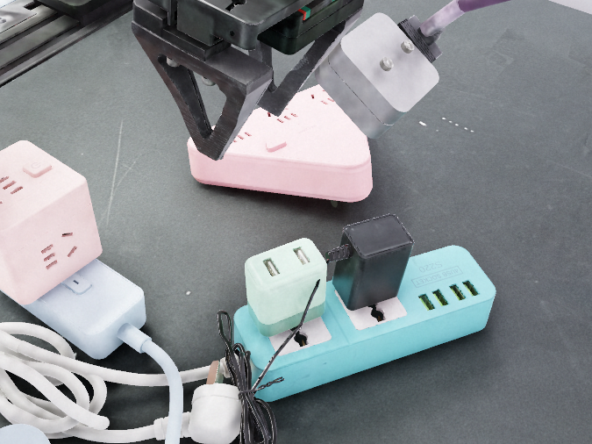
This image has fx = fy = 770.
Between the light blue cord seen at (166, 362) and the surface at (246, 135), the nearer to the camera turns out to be the light blue cord seen at (166, 362).
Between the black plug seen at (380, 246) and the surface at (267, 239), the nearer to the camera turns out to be the black plug seen at (380, 246).
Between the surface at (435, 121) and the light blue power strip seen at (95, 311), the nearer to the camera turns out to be the light blue power strip seen at (95, 311).
